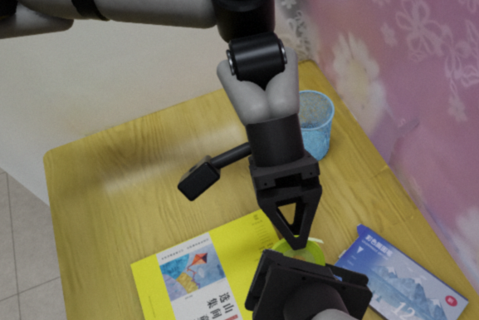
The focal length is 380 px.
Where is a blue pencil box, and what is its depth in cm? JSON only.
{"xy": [370, 255], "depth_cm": 59.9}
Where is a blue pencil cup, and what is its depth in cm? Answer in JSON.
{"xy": [320, 153], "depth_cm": 69.0}
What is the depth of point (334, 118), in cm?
75.6
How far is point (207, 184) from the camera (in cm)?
38.2
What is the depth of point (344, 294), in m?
0.353
